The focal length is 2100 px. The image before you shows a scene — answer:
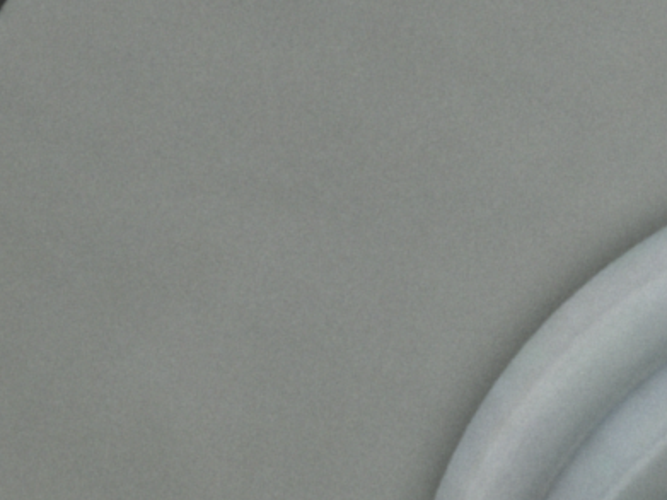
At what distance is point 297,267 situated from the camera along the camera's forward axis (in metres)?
0.174

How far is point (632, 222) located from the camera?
0.169 m

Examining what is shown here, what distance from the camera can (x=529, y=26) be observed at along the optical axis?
0.167 metres

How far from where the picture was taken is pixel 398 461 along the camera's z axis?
17.7 cm

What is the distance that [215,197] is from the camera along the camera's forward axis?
17.4 cm

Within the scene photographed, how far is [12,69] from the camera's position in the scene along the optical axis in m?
0.174

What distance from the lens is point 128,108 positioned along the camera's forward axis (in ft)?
0.568

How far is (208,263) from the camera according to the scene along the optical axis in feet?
0.574

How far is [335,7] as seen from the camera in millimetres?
169
